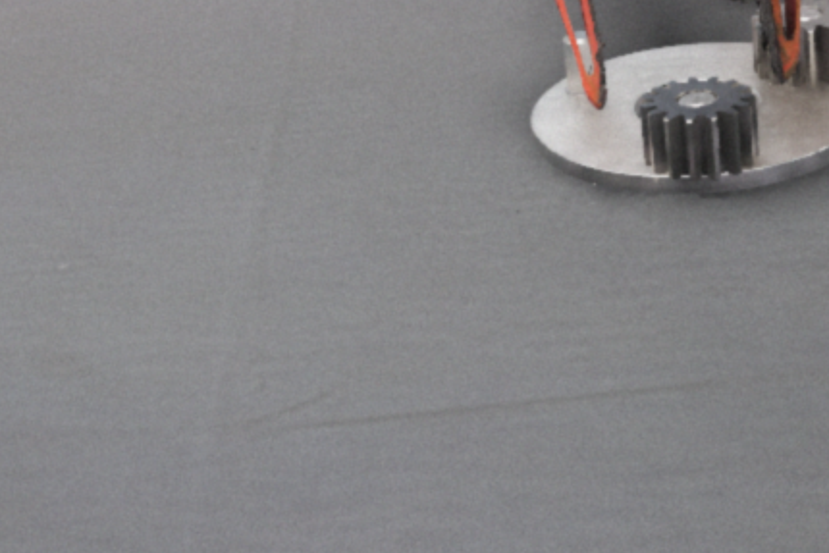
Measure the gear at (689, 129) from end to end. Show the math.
Physical span ≈ 4.2 cm
Edge pixels: (642, 129), (757, 129)
Span in pixels = 757 - 642 = 115 px
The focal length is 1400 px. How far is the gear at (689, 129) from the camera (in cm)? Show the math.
Distance from the camera = focal length * physical span / span in pixels = 1400 * 4.2 / 115 = 51.1 cm
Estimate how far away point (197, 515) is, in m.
0.416
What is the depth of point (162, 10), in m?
0.892
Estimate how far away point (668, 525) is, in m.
0.374
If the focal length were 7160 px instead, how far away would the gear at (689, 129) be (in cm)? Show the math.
Distance from the camera = focal length * physical span / span in pixels = 7160 * 4.2 / 115 = 261.5 cm
